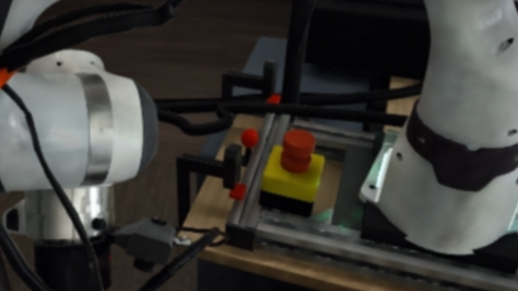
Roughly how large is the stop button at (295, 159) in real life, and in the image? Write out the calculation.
Real size ≈ 10.7 cm
Endpoints: (282, 211), (303, 130)
Apparent size = √((303 − 282)² + (211 − 130)²) = 84 px
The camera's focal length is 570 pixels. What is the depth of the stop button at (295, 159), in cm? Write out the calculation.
Distance = focal length × real size ÷ apparent size = 570 × 10.7 ÷ 84 = 72.6 cm
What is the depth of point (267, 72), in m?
0.883
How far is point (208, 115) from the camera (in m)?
2.470
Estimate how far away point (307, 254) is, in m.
0.702
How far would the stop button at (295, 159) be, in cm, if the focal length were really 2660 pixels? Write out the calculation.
Distance = focal length × real size ÷ apparent size = 2660 × 10.7 ÷ 84 = 338.8 cm
